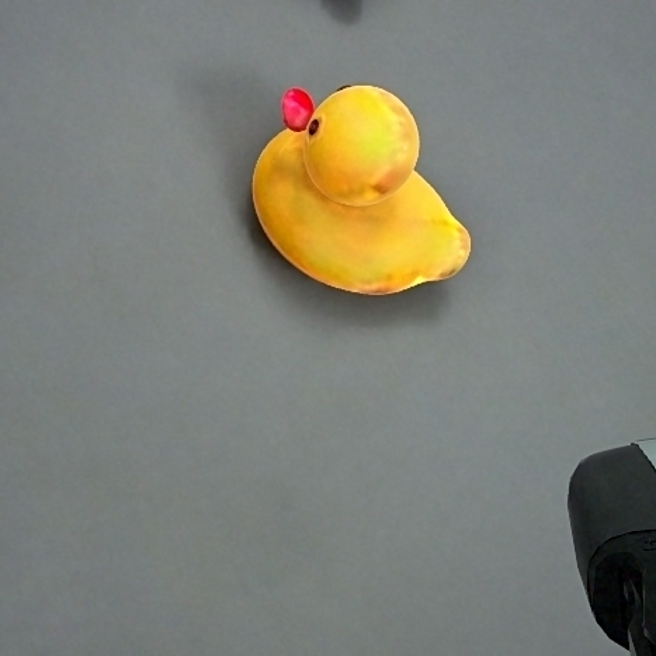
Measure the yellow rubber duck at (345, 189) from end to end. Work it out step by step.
True size ~ 8.1 cm
Edge pixels: (297, 88), (394, 292)
Size in pixels = sqrt((394 - 297)**2 + (292 - 88)**2) = 226 px
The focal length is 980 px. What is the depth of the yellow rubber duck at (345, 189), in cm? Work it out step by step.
Distance from the camera = focal length * true size / size in pixels = 980 * 8.1 / 226 = 35.1 cm
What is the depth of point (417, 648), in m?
0.34
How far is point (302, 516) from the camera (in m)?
0.34
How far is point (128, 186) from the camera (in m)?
0.35
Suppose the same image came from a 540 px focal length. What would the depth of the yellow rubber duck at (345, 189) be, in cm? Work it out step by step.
Distance from the camera = focal length * true size / size in pixels = 540 * 8.1 / 226 = 19.4 cm
